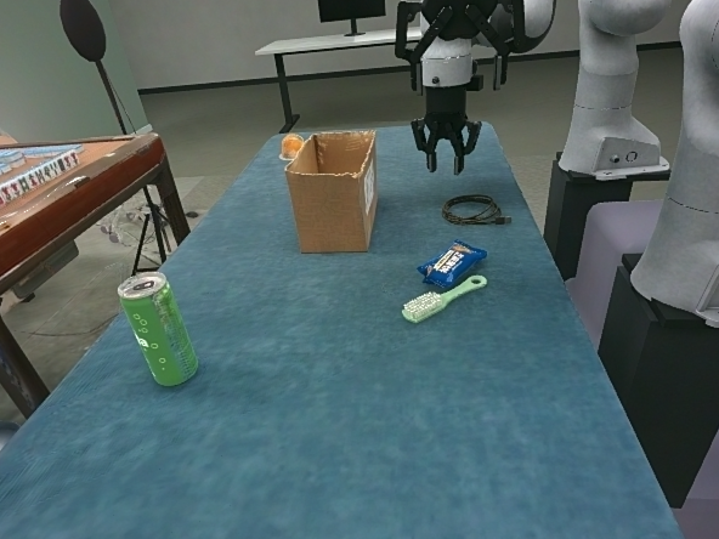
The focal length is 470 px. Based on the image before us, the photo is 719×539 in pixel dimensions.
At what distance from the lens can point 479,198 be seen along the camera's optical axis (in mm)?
993

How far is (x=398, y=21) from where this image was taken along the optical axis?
1.767ft

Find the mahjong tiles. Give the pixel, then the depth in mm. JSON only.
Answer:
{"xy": [3, 169], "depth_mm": 1535}

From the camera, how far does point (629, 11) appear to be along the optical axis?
0.83m

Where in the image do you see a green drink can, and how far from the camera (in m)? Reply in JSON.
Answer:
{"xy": [164, 346], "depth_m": 0.572}

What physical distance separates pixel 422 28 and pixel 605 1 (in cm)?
35.7

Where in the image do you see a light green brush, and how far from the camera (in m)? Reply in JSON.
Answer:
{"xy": [412, 313], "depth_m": 0.673}

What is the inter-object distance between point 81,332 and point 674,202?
7.183ft

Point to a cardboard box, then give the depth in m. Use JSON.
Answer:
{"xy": [345, 200], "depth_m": 0.807}

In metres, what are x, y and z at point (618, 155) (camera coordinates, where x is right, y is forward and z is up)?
(0.559, 1.016, 0.245)

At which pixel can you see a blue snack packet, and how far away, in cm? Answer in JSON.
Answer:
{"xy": [453, 259], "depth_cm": 74.9}

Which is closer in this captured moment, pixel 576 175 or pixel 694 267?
pixel 694 267

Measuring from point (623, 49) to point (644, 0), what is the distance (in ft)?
0.52

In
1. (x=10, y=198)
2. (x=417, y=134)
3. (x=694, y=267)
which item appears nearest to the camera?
(x=694, y=267)

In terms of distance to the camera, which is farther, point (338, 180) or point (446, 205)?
point (446, 205)

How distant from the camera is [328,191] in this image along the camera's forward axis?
80.0 cm

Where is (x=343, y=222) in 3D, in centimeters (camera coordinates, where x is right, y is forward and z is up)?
(-2.9, 83.3, 8.3)

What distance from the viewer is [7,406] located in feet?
5.56

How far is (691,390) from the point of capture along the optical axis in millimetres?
691

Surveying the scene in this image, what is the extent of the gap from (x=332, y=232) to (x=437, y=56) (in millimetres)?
352

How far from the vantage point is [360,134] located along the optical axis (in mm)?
973

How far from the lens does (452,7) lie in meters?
0.52
